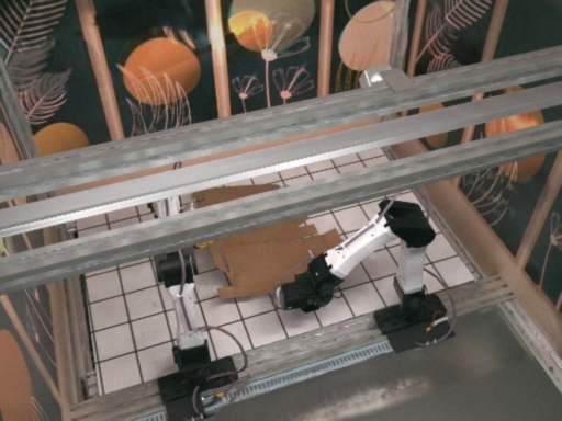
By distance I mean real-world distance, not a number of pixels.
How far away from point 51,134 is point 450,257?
1.272 meters

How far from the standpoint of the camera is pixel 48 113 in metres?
1.805

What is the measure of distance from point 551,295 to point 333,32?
101.7cm

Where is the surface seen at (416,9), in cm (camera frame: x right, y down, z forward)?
(42.1, -62.5, 190.2)

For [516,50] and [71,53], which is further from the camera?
[71,53]

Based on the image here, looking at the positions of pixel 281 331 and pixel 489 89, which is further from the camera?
pixel 281 331

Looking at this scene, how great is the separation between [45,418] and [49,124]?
0.923m

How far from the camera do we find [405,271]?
5.040 feet

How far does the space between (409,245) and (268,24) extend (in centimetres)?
84.1

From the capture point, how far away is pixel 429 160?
79.4 cm

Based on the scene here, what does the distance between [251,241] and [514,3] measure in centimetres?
96.6

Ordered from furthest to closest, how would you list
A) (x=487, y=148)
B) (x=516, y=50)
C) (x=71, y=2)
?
(x=71, y=2)
(x=516, y=50)
(x=487, y=148)

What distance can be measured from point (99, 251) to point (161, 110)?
1.312 metres

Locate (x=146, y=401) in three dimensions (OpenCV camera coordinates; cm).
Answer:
(-34.0, 48.4, 154.9)

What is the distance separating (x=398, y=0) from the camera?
6.323ft

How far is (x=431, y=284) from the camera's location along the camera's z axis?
180.4cm

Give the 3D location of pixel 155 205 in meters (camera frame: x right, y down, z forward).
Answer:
(-0.304, -0.012, 1.484)

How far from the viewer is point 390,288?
70.60 inches

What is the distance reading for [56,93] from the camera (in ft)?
5.806

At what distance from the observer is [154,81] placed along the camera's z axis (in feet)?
6.071

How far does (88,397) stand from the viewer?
5.290 ft

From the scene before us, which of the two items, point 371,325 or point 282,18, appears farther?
point 282,18

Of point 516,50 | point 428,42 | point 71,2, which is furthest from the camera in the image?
point 428,42
